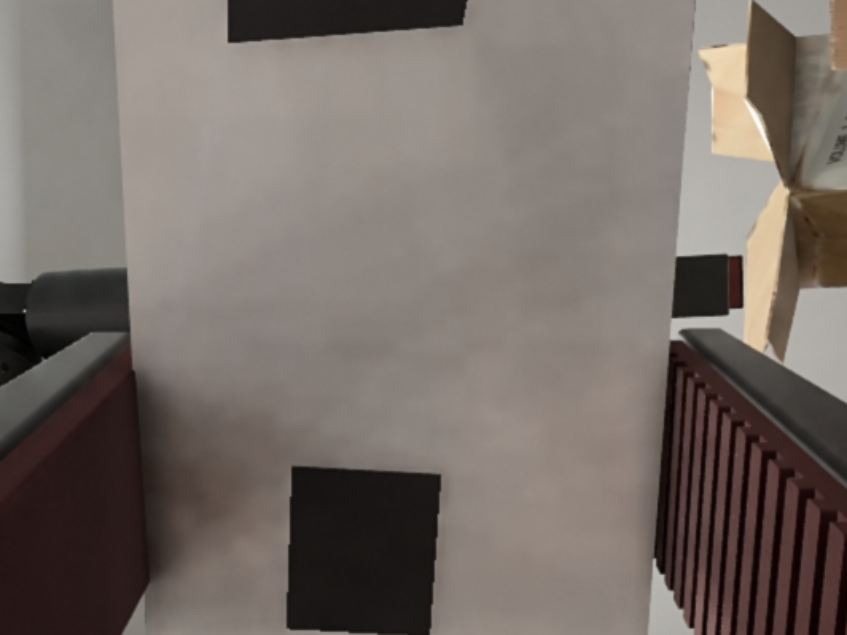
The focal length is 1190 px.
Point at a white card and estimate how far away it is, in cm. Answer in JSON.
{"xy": [425, 126], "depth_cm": 10.3}
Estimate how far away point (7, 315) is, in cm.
57.8
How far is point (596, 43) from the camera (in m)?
0.101
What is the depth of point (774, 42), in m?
1.125
